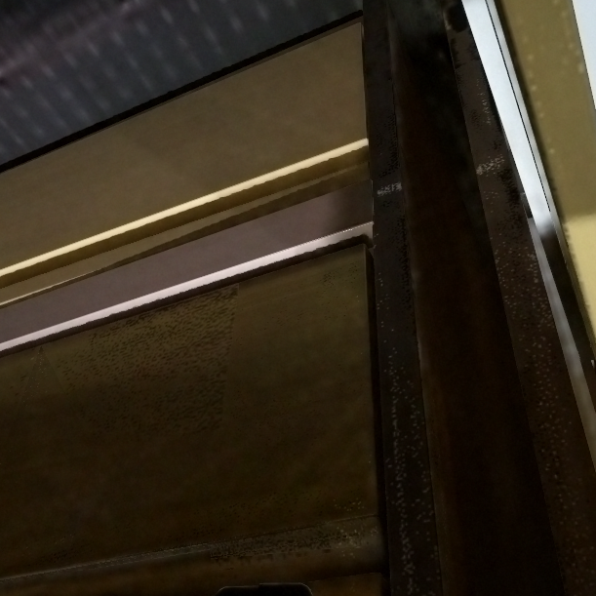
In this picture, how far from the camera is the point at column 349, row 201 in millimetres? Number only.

406

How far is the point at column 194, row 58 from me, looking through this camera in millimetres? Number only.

613

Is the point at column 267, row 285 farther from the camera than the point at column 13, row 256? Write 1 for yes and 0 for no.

0

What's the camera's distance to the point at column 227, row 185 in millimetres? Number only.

482

